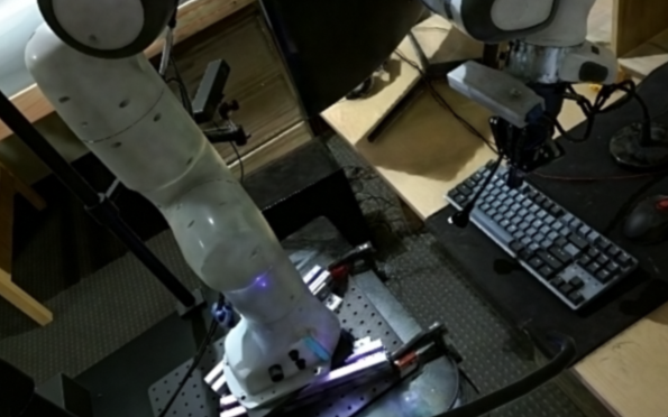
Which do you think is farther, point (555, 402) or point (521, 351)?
point (521, 351)

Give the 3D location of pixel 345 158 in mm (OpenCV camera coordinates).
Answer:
(55, -242, 2547)

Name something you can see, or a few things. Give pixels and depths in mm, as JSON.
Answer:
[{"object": "mouse", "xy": [657, 219], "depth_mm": 861}]

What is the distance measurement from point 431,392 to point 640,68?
2.766ft

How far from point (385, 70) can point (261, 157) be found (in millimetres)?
1226

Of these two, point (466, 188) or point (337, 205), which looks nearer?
point (466, 188)

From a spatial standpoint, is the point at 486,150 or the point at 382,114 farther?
the point at 382,114

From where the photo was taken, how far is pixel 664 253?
852 mm

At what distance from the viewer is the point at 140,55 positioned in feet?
1.80

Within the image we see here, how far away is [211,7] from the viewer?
2.03 m

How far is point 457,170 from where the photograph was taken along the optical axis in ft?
3.75

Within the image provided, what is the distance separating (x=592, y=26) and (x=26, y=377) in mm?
1384

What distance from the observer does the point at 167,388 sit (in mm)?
1032

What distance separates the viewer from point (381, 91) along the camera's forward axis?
1451 millimetres

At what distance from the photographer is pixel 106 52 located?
44.6 cm

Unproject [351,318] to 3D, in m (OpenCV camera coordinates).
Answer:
(0.034, 0.210, 0.997)

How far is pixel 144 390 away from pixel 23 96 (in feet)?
4.49

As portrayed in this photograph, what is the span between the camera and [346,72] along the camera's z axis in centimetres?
122.0
